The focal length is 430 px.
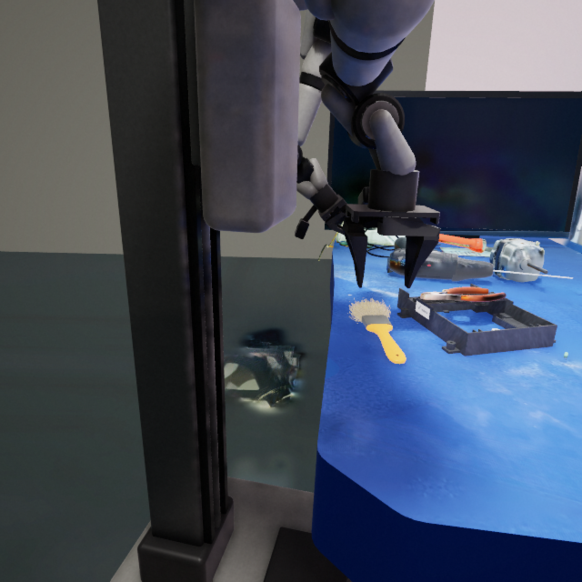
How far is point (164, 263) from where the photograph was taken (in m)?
0.609

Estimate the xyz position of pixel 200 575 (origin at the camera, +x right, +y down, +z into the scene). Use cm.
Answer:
(-15.6, 48.9, 74.7)

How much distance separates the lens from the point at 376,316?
1.924 ft

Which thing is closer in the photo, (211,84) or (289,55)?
(211,84)

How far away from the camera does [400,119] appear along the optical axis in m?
0.476

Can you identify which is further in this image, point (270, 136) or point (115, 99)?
point (115, 99)

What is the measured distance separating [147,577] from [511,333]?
74.4 centimetres

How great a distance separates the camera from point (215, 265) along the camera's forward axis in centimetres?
67.7

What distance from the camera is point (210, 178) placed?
20.55 inches

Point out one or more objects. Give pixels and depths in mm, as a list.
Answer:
- orange handled brush (368, 309): 599 mm
- orange soldering iron (481, 244): 1009 mm
- red handled pliers (455, 291): 612 mm

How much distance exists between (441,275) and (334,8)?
1.945 ft

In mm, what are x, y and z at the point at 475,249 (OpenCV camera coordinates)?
(432, -97, 1017)

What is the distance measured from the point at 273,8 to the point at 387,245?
26.83 inches

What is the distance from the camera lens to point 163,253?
60.5 centimetres

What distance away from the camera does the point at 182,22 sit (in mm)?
516

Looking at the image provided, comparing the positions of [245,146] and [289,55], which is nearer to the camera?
[245,146]

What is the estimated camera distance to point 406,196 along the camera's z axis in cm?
50.2

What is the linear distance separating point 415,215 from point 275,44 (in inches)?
9.73
